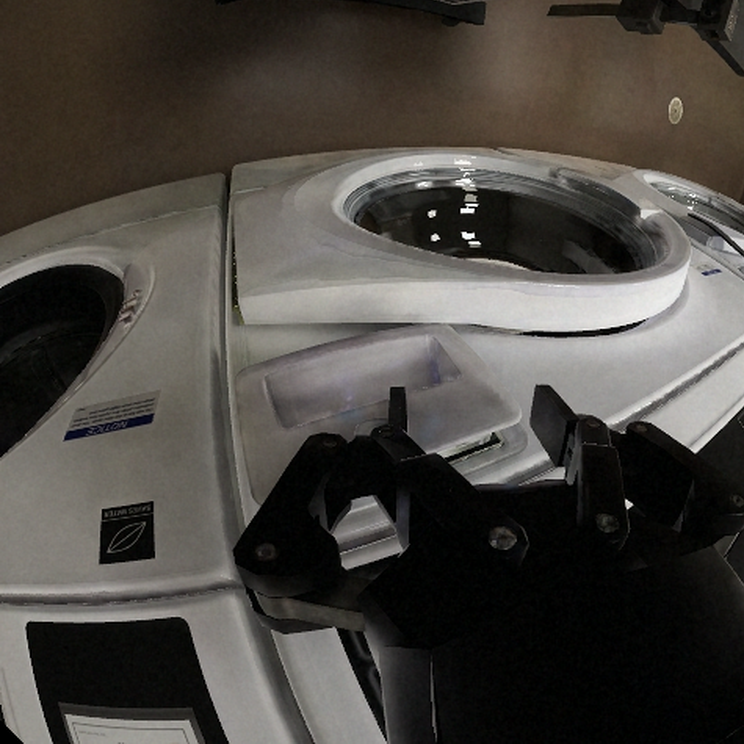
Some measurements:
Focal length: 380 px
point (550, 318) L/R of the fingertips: Right.
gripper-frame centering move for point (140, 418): 20.4 cm left, 3.3 cm down.
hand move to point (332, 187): 10.7 cm left, 13.2 cm up, 32.2 cm forward.
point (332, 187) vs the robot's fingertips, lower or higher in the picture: Higher.
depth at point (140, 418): 20.9 cm.
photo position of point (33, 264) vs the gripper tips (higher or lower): Higher.
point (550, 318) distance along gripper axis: 10.2 cm.
